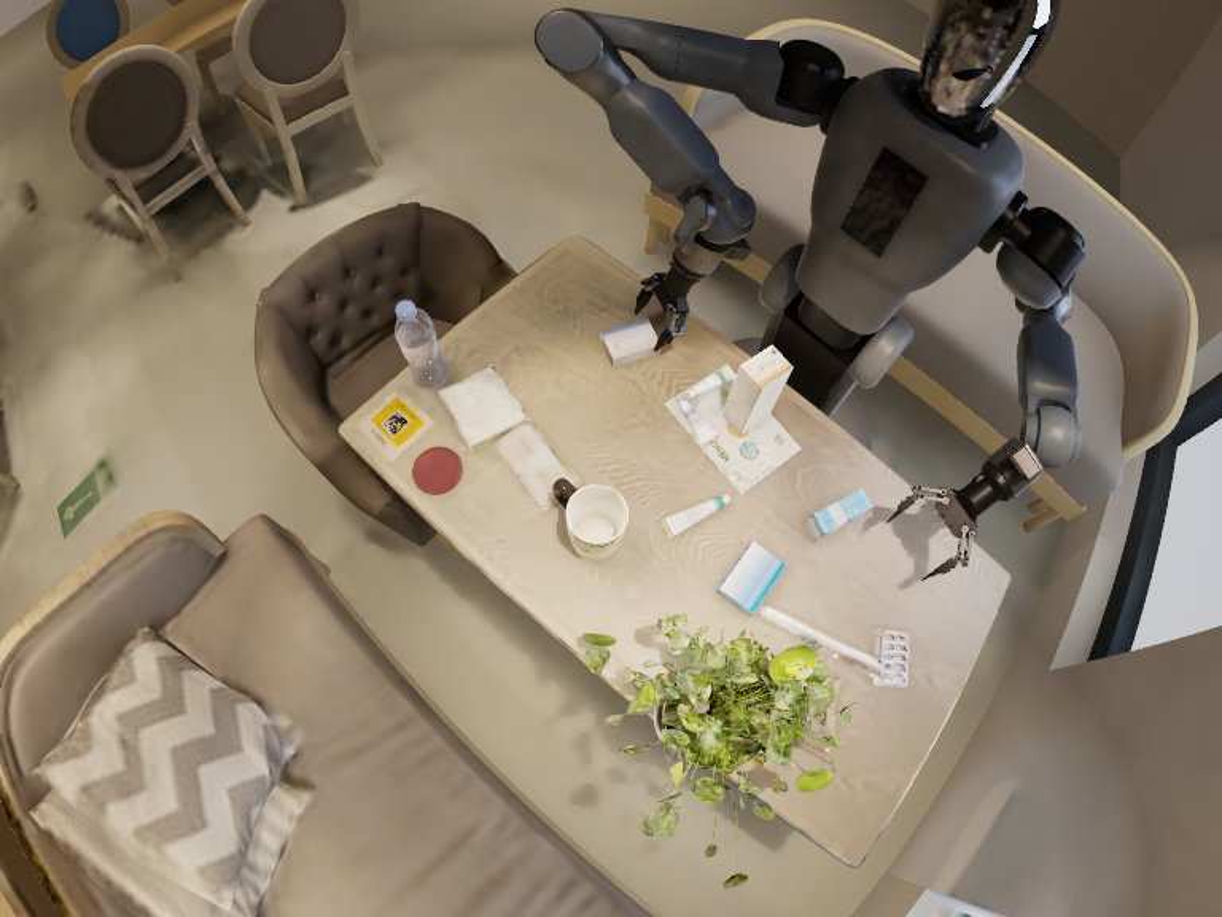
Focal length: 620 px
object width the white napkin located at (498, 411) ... 11.4 centimeters
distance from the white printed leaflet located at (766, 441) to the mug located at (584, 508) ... 36.0 centimeters
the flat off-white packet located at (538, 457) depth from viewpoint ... 105.0 centimeters
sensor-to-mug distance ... 97.7 centimeters
